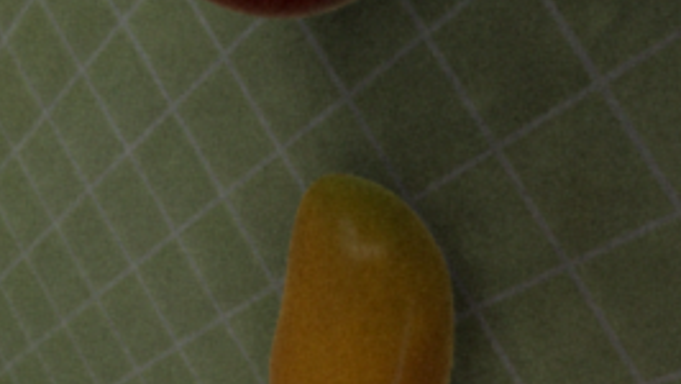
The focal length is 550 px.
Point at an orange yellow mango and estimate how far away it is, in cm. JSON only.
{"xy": [395, 282], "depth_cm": 16.7}
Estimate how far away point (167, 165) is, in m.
0.263
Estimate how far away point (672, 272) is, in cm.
17.6
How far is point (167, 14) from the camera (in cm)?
24.5
